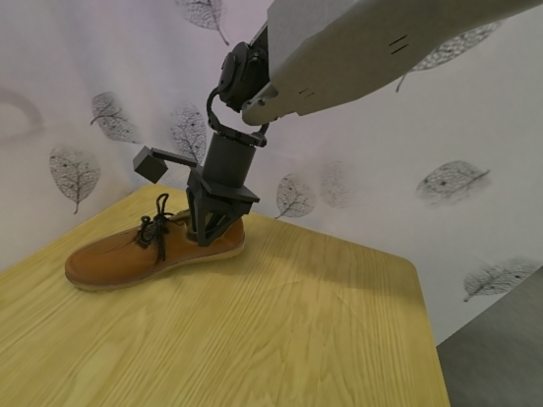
(1) Estimate how far from the lens the spot at 538,304 is. In centimetres, please. Roughly is fine.
Solution: 132 centimeters
(2) Can you tell how far the spot at 164,386 is from the camera, in centimetres? Roughly is fine.
Solution: 22 centimeters
(3) distance camera the brown shoe @ 112,270
In centimetres, please. Roughly is fine.
Solution: 28 centimeters
(4) Find the depth of the spot at 216,307. In centimetres, please. Roughly is fine.
Solution: 30 centimeters
